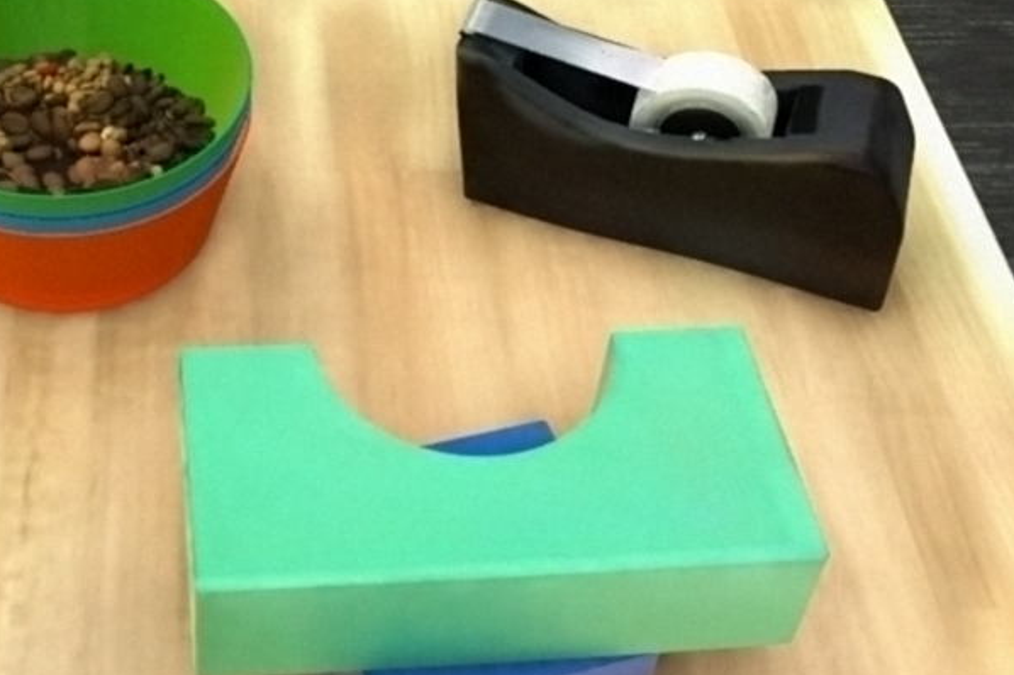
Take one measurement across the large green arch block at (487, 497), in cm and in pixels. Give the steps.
Physical size ≈ 15.2 cm
Endpoints: (184, 514), (801, 480)
Apparent size = √((801 − 184)² + (514 − 480)²) = 618 px
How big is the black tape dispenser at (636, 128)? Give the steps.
Physical size ≈ 14.4 cm
Endpoints: (456, 79), (906, 202)
Apparent size = √((906 − 456)² + (202 − 79)²) = 467 px
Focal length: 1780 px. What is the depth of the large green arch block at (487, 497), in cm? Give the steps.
Distance from the camera = focal length × physical size / apparent size = 1780 × 15.2 / 618 = 43.8 cm
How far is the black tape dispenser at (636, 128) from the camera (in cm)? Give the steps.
Distance from the camera = focal length × physical size / apparent size = 1780 × 14.4 / 467 = 54.9 cm
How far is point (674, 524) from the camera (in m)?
0.428
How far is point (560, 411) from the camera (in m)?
0.550
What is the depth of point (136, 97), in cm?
59.4
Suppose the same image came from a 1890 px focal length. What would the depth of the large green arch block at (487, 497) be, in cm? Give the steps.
Distance from the camera = focal length × physical size / apparent size = 1890 × 15.2 / 618 = 46.5 cm
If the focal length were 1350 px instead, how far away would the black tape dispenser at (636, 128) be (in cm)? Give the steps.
Distance from the camera = focal length × physical size / apparent size = 1350 × 14.4 / 467 = 41.6 cm
